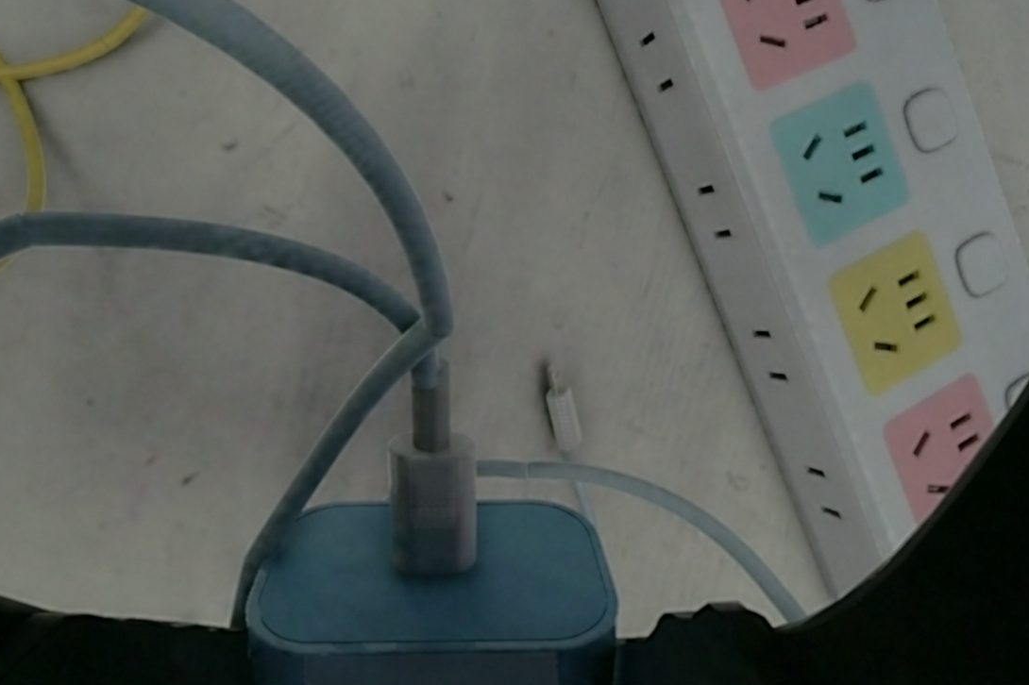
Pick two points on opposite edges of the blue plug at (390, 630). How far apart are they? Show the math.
Actual size ≈ 4.0 cm
Endpoints: (248, 630), (617, 630)
Size in pixels = 617 - 248 = 369 px
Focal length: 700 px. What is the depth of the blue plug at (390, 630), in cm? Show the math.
Depth = focal length * actual size / size in pixels = 700 * 4.0 / 369 = 7.6 cm
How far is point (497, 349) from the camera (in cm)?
18.8
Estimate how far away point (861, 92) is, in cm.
18.0
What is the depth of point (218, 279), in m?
0.171
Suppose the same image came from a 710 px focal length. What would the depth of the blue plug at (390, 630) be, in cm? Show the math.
Depth = focal length * actual size / size in pixels = 710 * 4.0 / 369 = 7.7 cm
